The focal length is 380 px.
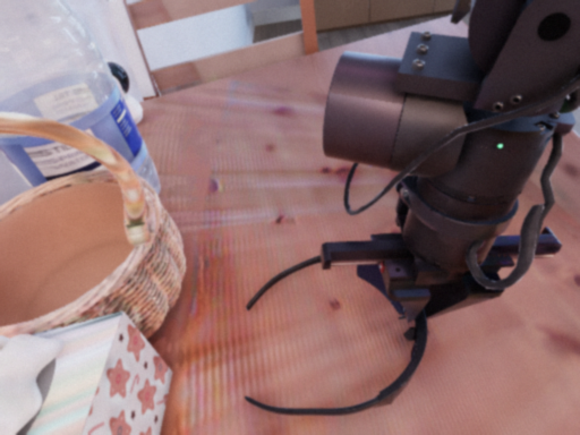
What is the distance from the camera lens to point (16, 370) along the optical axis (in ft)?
0.787

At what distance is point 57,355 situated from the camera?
0.270m

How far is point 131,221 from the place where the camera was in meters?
0.314

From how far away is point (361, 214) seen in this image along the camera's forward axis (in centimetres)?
48.2

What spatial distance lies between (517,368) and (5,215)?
519 millimetres

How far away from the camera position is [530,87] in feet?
0.514

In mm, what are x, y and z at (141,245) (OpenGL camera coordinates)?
(-129, -24, -332)

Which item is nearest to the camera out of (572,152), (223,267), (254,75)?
(223,267)

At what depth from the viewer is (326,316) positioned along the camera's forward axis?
38.7 centimetres

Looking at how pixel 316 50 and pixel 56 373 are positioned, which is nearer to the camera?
pixel 56 373

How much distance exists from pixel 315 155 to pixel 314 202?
104 mm

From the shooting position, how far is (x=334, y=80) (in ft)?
0.658

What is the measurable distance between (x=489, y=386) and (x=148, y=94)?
31.63 inches

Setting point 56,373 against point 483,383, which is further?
point 483,383

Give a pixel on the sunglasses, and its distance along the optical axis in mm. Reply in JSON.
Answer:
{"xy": [398, 384], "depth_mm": 278}

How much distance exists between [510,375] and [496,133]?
24.2cm

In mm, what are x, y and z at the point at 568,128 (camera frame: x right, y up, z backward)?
(132, 42, -183)

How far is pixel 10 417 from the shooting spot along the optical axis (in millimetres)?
224
